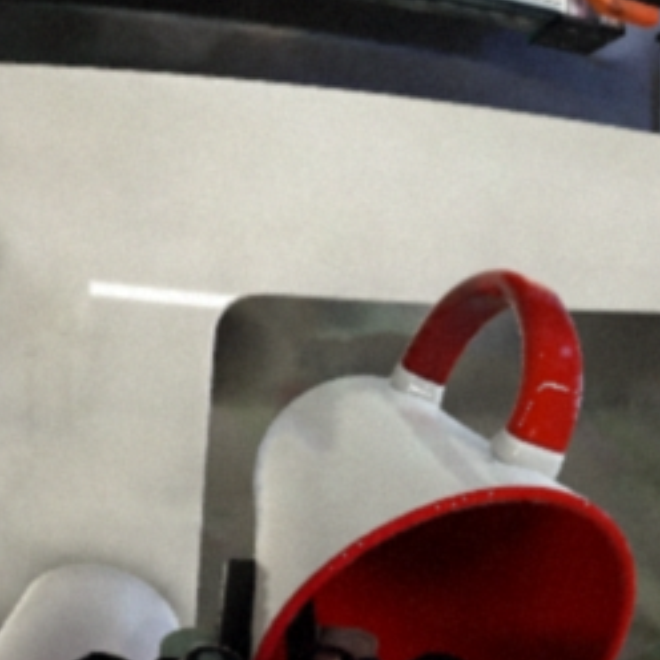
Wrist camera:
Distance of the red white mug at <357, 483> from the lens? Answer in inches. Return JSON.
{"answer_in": 5.3}

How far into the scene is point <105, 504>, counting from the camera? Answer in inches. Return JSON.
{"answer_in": 10.2}

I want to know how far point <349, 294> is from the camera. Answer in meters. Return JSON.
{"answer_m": 0.259}

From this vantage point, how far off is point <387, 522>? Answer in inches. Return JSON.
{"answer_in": 4.5}

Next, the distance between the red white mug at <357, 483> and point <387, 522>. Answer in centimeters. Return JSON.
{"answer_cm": 2.2}

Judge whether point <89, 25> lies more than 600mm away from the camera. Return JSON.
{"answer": false}

